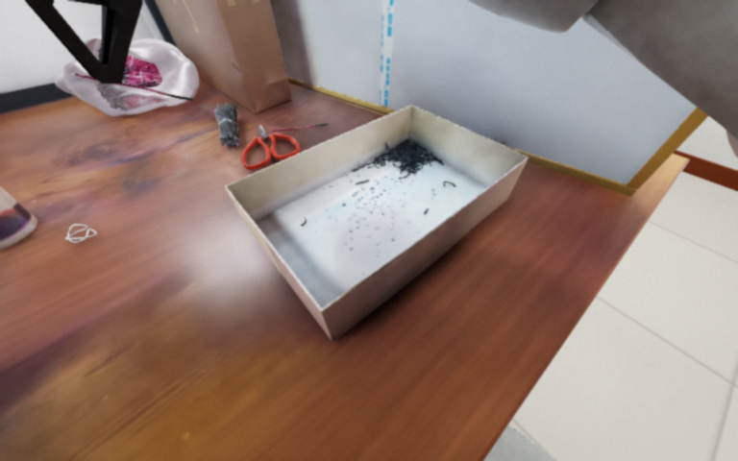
Q: Let me know the depth of the cardboard box tray @ [340, 239].
A: 26.4 centimeters
Q: Which one is closer up, point [676, 401] or the red handled scissors @ [265, 146]?
A: the red handled scissors @ [265, 146]
Q: how far is it the cardboard box tray @ [340, 239] to the red handled scissors @ [265, 146]
A: 19.9 centimeters
Q: Estimate depth: point [652, 416].
A: 77.6 centimeters
Q: Where along the depth axis is point [463, 420], counting from the camera?
A: 16.9 centimeters
